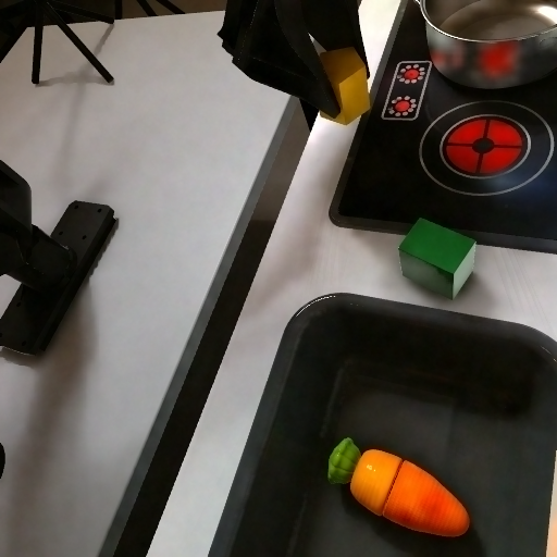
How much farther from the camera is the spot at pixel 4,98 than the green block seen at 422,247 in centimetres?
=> 54.5 centimeters
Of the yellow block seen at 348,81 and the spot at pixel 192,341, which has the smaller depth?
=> the yellow block seen at 348,81
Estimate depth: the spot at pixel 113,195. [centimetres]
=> 62.6 centimeters
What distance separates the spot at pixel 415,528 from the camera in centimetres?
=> 28.4 centimeters
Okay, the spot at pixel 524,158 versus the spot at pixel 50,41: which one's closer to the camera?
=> the spot at pixel 524,158
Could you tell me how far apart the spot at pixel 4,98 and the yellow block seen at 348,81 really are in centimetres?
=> 75.0 centimeters
